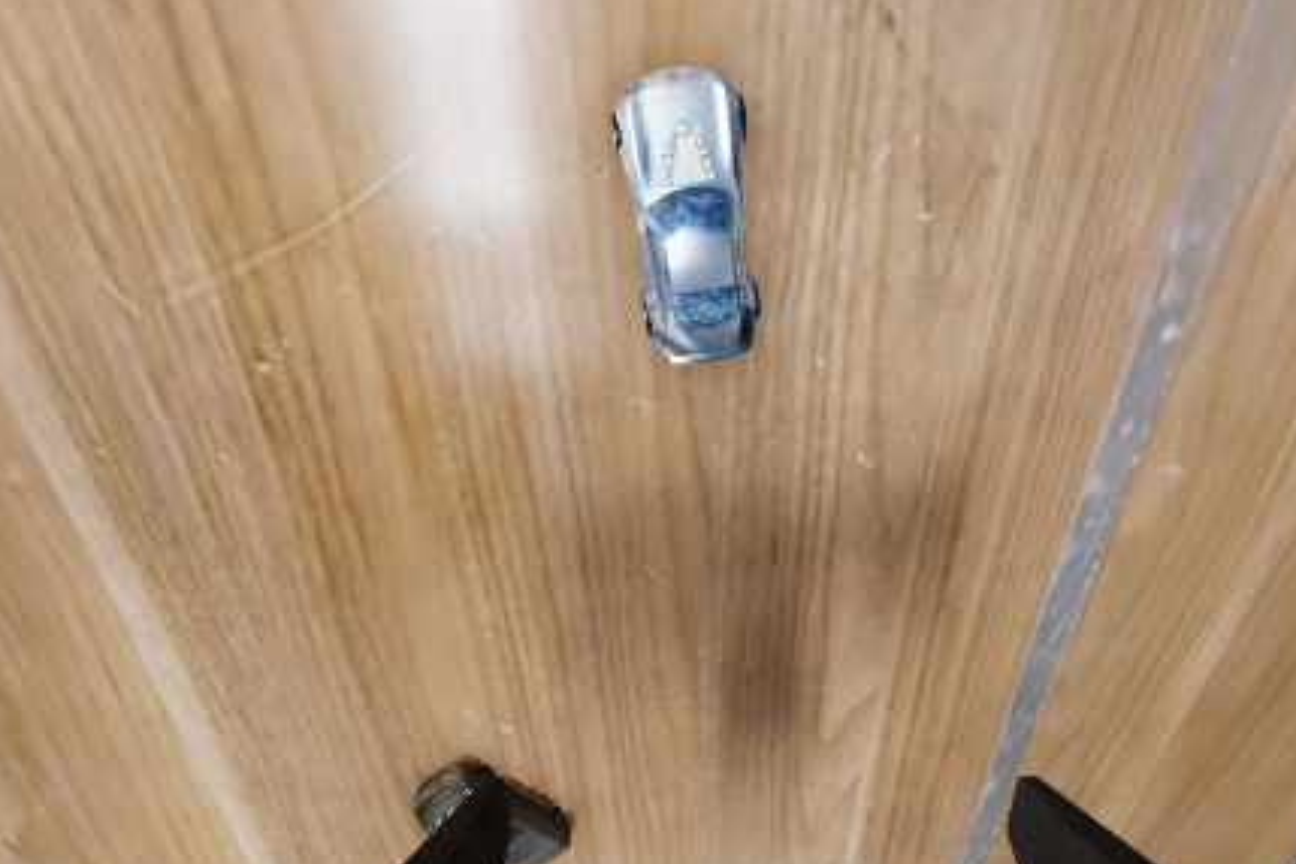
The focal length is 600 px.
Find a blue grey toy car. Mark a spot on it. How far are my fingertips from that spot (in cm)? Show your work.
Where the fingertips would meet: pixel (759, 800), depth: about 10.6 cm
Blue grey toy car: pixel (675, 222), depth: about 15.2 cm
Ahead = object depth - fingertip depth = 15.2 - 10.6 = 4.6 cm
Right of the fingertips: about -1.7 cm
Down from the fingertips: about -11.9 cm
Straight-line distance = sqrt(ahead^2 + right^2 + down^2) = sqrt(4.6^2 + (-1.7)^2 + (-11.9)^2) = 12.9 cm
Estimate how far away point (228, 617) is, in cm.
20.5
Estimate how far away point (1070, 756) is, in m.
0.32
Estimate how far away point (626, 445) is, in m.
0.20
